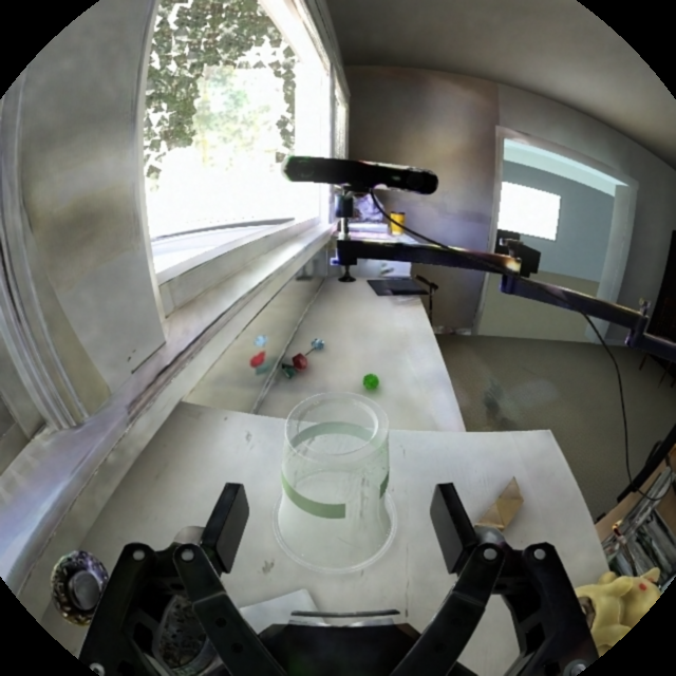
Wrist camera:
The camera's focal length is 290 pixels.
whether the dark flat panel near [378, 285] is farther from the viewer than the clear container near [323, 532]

yes

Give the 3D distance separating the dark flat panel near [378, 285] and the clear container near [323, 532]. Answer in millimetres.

about 1267 millimeters

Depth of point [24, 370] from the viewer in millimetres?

about 118 millimeters

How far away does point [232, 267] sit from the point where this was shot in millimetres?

about 523 millimeters

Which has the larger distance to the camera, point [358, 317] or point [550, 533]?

point [358, 317]

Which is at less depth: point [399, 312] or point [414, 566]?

point [414, 566]

